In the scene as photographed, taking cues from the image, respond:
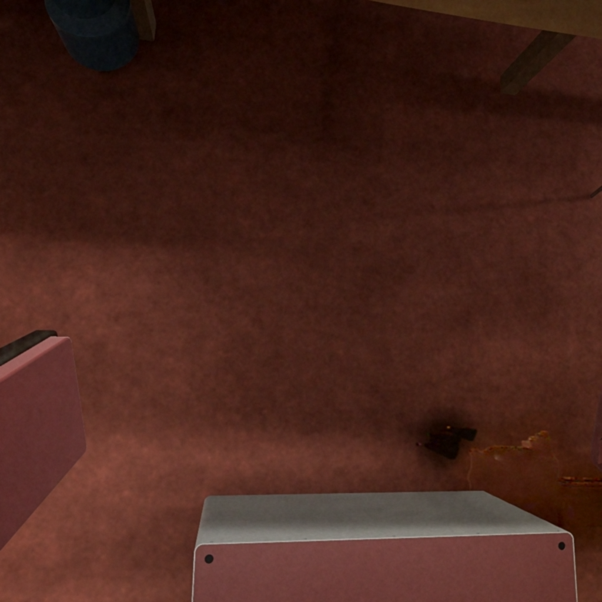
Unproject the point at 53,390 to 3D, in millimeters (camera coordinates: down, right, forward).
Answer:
(14, -38, 72)

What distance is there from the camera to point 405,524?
2.475ft

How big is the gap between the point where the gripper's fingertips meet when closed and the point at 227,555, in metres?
0.68

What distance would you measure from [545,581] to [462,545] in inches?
5.69

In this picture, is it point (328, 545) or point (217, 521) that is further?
point (217, 521)

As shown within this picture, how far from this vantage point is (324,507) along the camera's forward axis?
2.758 feet

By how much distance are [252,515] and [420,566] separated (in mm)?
273

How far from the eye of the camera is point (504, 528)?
2.430 feet

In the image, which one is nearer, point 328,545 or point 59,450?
point 59,450

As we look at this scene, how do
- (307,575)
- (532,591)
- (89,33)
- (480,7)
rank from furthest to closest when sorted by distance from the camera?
1. (89,33)
2. (532,591)
3. (307,575)
4. (480,7)

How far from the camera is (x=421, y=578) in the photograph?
69.1 cm

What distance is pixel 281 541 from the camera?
67.0cm

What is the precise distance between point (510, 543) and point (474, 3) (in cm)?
73.2

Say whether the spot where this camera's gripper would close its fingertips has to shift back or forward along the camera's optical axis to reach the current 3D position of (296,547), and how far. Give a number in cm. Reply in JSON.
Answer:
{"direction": "forward", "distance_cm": 59.4}

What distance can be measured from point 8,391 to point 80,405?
0.063 feet

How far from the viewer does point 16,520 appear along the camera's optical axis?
6.3 centimetres

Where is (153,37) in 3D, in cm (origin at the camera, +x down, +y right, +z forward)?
(-58.6, -32.9, 104.8)

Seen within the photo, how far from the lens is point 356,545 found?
2.243 ft

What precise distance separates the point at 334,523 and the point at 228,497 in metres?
0.24

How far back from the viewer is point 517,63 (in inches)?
43.63

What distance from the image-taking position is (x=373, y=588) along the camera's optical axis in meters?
0.68

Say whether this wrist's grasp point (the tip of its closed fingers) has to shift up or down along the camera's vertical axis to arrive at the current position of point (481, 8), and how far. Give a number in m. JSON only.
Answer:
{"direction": "up", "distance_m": 0.191}

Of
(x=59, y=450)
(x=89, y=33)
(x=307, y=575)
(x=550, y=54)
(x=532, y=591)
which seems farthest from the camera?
(x=550, y=54)

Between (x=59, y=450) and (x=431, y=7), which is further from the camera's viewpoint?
(x=431, y=7)

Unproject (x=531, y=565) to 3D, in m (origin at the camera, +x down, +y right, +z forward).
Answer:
(0.402, 0.350, 0.717)

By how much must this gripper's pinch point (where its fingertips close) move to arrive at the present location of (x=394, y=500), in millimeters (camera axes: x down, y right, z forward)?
(362, 172, 814)
